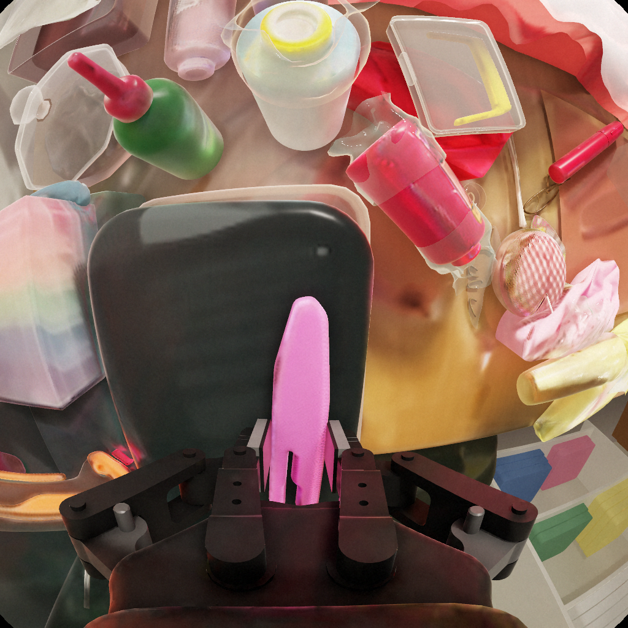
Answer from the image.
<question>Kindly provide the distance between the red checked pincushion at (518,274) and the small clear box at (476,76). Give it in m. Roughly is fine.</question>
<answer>0.14 m or so.</answer>
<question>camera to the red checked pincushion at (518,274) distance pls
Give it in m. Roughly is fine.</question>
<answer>About 0.19 m.</answer>
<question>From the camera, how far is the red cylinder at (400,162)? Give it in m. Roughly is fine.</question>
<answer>0.14 m, roughly.</answer>
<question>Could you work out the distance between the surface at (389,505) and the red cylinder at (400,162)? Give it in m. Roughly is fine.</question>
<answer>About 0.16 m, straight-line.</answer>
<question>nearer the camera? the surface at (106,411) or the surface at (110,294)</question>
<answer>The surface at (110,294) sits closer.</answer>
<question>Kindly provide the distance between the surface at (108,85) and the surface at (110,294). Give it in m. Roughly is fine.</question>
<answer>About 0.10 m apart.</answer>
